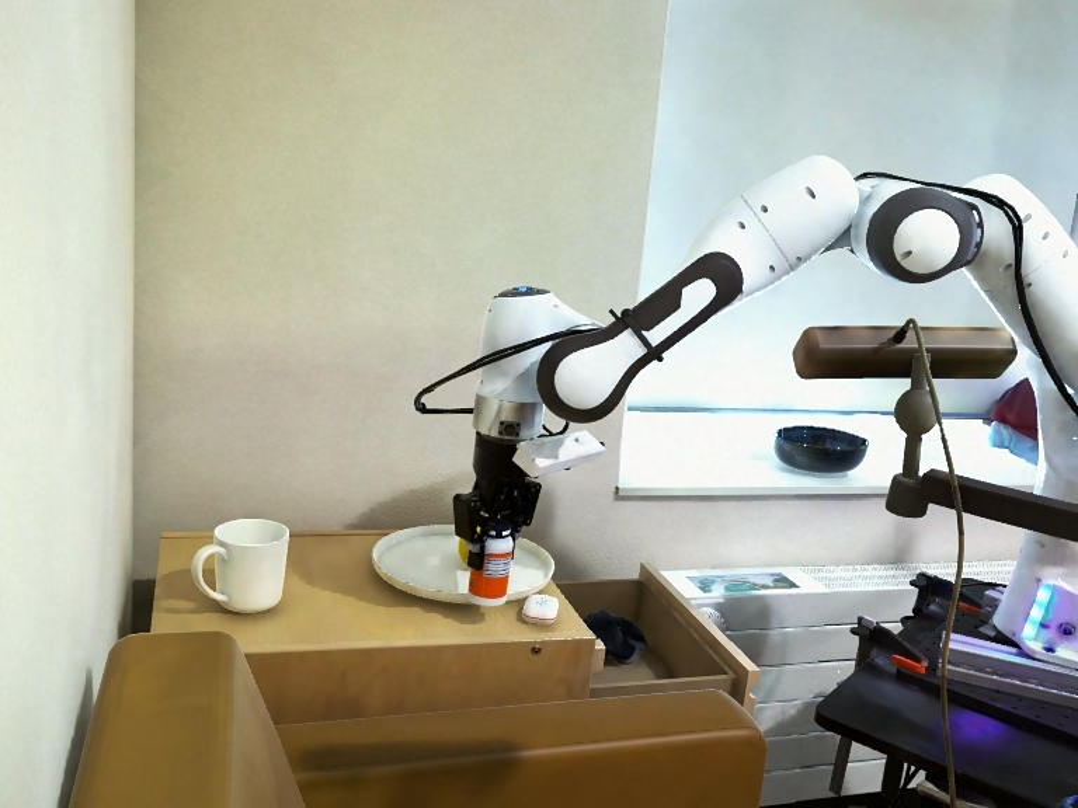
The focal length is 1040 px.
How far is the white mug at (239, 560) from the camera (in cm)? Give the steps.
Physical size ~ 12.1 cm
Opposite edges: (233, 611), (244, 519)
Size in the image = sqrt((244 - 233)**2 + (611 - 519)**2) = 93 px
Depth = focal length * physical size / size in the image = 1040 * 12.1 / 93 = 135.3 cm
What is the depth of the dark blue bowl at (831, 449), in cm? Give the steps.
Physical size ~ 17.7 cm
Opposite edges: (773, 449), (867, 449)
Size in the image = 867 - 773 = 94 px
Depth = focal length * physical size / size in the image = 1040 * 17.7 / 94 = 195.8 cm
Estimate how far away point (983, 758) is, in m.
1.131
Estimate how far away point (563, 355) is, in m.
1.137
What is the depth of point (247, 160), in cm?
153.7
